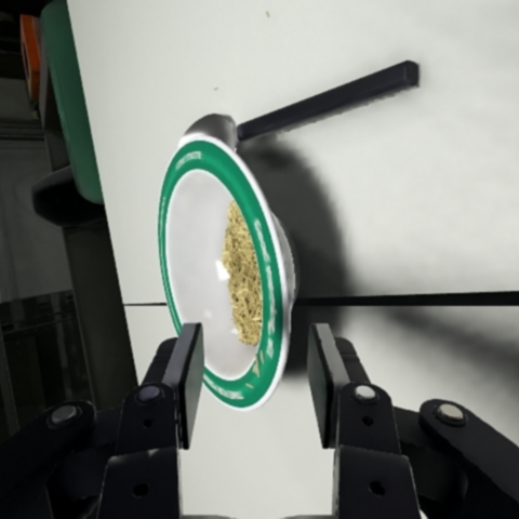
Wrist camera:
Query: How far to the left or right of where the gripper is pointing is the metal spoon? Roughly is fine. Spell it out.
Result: Right by five centimetres.
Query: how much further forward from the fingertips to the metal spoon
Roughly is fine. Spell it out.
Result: Three centimetres.
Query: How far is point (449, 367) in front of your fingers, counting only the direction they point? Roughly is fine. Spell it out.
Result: One centimetre.
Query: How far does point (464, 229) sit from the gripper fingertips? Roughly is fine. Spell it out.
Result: Nine centimetres.
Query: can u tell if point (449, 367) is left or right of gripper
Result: Right.
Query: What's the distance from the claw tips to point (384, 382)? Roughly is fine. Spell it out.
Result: Eight centimetres.
